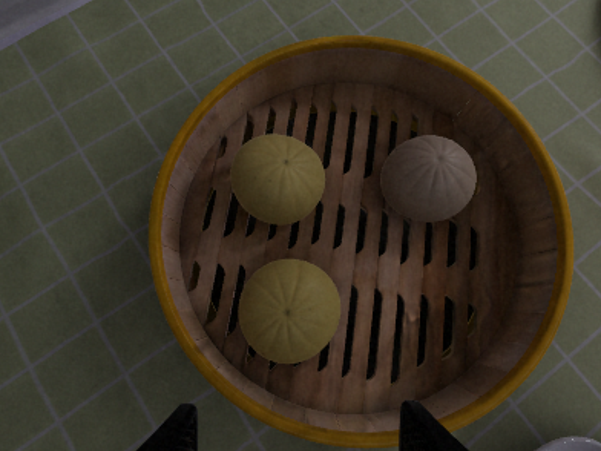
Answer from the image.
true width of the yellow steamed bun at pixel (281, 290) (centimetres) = 5.3
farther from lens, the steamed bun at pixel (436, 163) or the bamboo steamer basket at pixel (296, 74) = bamboo steamer basket
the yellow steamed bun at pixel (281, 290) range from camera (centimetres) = 16.6
